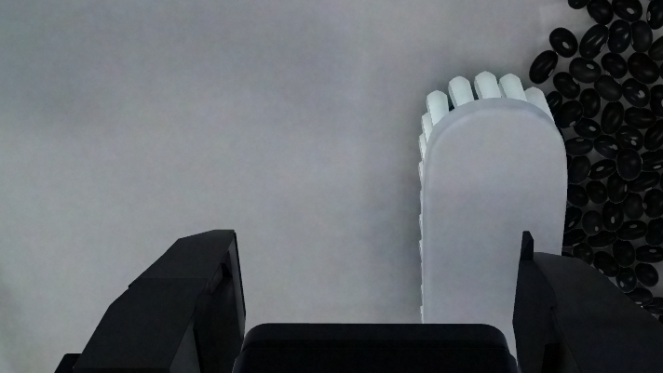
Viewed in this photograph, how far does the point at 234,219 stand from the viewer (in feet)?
0.704

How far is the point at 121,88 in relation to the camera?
7.83 inches

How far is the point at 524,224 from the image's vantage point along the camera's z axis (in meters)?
0.179

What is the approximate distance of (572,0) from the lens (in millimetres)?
177

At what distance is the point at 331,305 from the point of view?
0.742 ft

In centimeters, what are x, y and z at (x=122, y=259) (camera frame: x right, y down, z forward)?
(-6.2, 2.2, 22.3)

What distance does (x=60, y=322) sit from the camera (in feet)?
0.770

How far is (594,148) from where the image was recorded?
19.5cm

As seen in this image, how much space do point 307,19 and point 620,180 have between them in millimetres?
94

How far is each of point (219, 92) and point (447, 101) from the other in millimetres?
60

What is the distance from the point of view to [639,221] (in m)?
0.204

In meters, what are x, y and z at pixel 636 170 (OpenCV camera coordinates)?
(0.082, -0.004, 0.192)

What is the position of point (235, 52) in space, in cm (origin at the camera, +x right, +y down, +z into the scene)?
(-2.4, -3.4, 19.3)

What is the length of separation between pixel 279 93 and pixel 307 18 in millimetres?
21

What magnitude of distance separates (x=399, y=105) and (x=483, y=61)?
0.025 m

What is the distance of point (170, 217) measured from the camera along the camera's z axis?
0.215m
